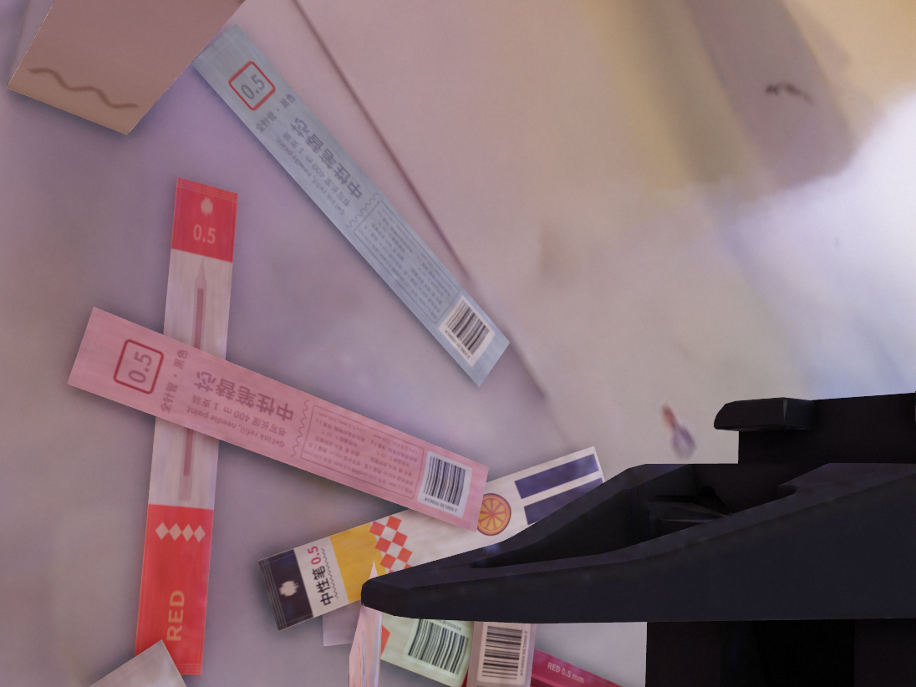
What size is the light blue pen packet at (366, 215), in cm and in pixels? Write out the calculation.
Actual span ≈ 17.1 cm
Opposite edges: (213, 43), (496, 361)
Span in the image = √((496 - 213)² + (361 - 43)²) = 426 px
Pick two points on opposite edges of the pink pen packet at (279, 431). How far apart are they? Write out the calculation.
Actual span ≈ 2.8 cm
Opposite edges: (270, 457), (296, 388)
Span in the image = √((296 - 270)² + (457 - 388)²) = 74 px
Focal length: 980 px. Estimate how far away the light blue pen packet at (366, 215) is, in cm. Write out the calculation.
Depth = focal length · actual span / span in the image = 980 · 17.1 / 426 = 39.3 cm
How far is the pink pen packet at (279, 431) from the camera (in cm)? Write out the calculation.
Depth = focal length · actual span / span in the image = 980 · 2.8 / 74 = 37.1 cm
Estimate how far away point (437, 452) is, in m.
0.391
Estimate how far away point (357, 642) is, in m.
0.105
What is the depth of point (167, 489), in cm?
33.4
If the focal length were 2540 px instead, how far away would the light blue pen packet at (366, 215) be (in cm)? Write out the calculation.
Depth = focal length · actual span / span in the image = 2540 · 17.1 / 426 = 102.0 cm
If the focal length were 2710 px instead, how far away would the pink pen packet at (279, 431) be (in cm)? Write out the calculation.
Depth = focal length · actual span / span in the image = 2710 · 2.8 / 74 = 102.5 cm
